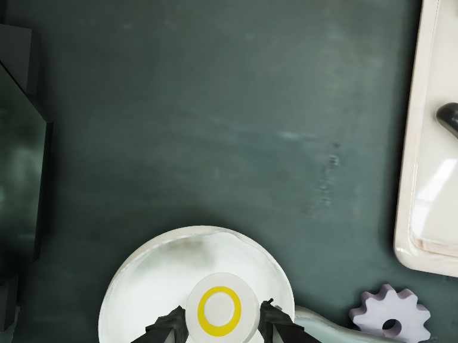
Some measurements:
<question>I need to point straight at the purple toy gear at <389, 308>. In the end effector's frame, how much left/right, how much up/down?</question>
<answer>110 millimeters right; 20 millimeters down</answer>
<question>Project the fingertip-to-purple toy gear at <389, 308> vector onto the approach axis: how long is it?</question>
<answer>42 millimeters</answer>
